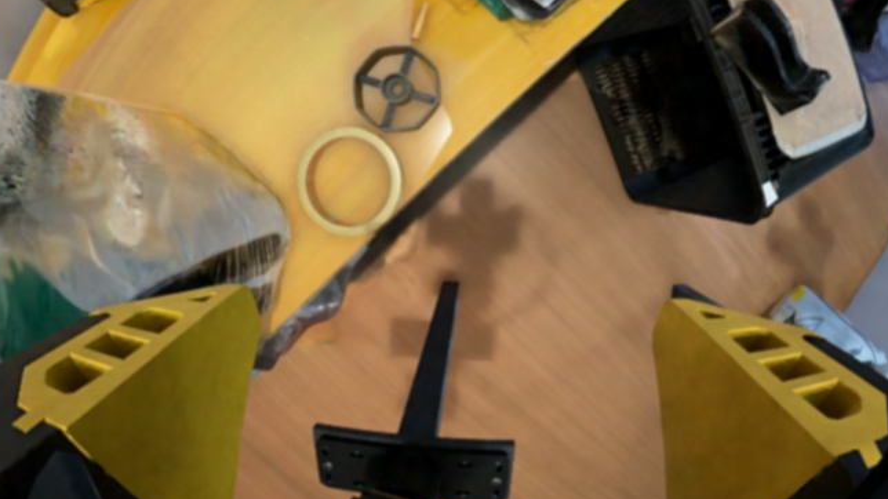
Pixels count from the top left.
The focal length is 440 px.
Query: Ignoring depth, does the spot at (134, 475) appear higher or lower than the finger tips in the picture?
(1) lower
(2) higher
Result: (1) lower
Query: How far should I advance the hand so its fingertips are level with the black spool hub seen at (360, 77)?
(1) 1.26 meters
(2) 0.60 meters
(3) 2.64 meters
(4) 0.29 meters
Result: (4) 0.29 meters
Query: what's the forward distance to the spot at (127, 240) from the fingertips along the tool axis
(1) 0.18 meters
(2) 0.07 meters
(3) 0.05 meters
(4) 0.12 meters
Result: (2) 0.07 meters
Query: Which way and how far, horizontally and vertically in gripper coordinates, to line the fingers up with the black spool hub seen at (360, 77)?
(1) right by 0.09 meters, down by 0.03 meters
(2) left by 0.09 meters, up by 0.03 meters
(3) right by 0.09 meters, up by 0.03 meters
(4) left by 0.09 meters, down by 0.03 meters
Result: (4) left by 0.09 meters, down by 0.03 meters
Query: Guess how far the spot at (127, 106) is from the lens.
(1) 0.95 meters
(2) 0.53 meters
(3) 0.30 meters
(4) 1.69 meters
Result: (3) 0.30 meters
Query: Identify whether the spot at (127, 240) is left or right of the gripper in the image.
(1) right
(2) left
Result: (2) left
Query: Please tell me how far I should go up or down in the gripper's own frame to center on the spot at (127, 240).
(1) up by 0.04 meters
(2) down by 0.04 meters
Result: (2) down by 0.04 meters
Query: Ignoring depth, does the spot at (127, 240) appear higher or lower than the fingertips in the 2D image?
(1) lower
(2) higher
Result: (2) higher
